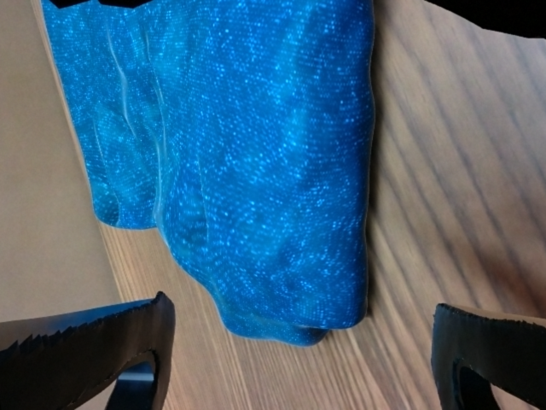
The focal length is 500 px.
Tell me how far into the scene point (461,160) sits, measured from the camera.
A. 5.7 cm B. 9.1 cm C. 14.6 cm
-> C
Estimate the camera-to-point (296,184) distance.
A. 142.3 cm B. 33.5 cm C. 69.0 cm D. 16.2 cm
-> D
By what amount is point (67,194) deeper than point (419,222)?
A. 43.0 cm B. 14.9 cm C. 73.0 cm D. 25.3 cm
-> D
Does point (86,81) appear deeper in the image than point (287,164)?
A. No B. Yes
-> B
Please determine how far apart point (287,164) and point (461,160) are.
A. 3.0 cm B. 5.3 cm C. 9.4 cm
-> B
